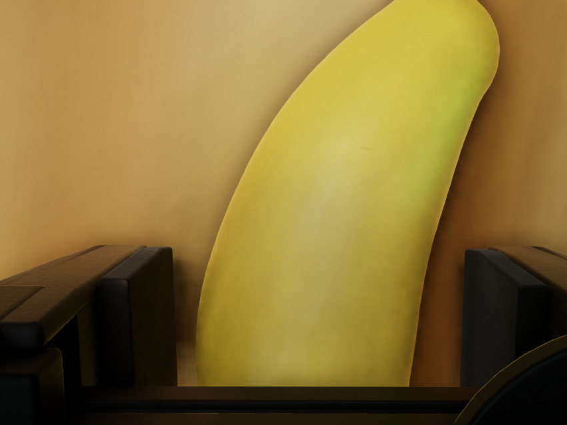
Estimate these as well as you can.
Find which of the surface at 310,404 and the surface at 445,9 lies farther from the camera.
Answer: surface at 445,9
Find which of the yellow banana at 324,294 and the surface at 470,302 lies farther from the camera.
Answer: surface at 470,302
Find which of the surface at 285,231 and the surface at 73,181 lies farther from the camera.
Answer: surface at 73,181
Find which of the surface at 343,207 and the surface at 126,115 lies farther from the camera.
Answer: surface at 126,115
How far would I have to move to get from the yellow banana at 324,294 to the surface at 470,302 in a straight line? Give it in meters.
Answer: 0.03
